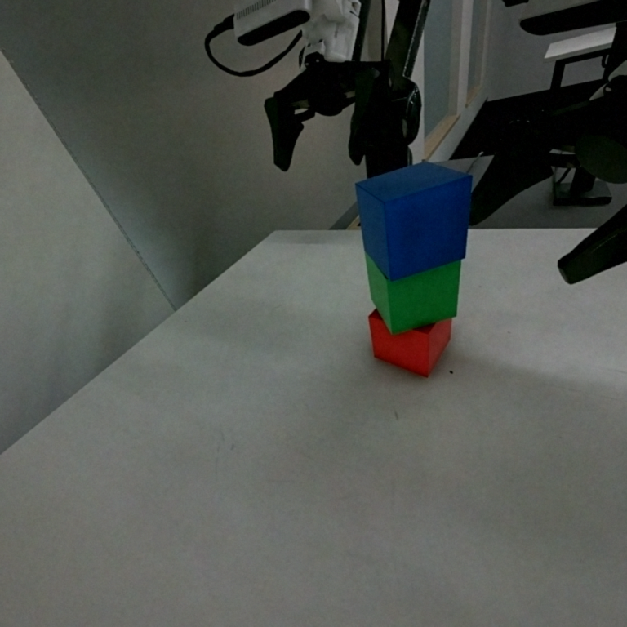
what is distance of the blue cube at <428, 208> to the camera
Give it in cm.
16
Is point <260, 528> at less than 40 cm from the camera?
Yes.
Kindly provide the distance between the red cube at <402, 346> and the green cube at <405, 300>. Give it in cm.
5
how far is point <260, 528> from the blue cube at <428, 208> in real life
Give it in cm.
22
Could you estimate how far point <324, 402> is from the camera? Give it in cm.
24
